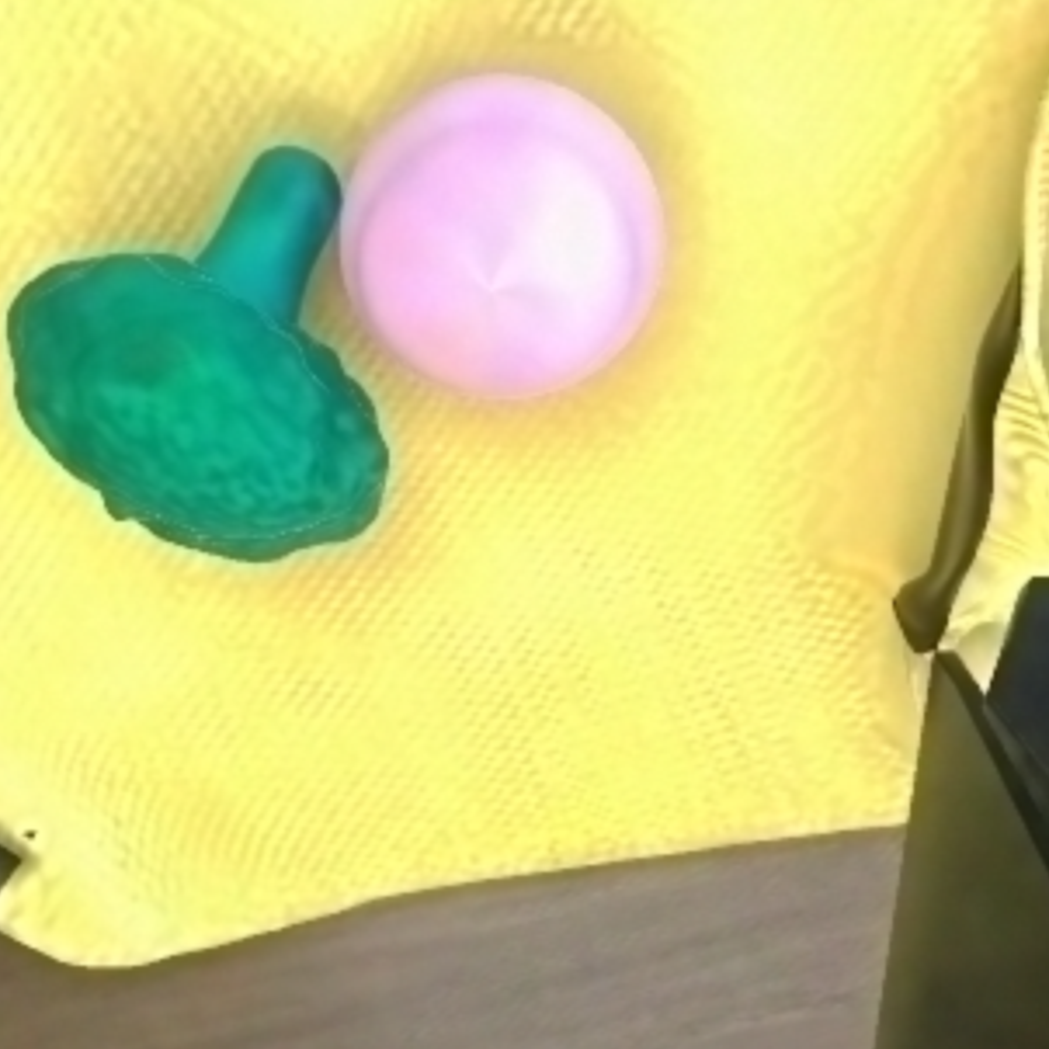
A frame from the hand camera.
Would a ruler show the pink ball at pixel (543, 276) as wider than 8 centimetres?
No
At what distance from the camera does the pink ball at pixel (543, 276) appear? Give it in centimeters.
23.3
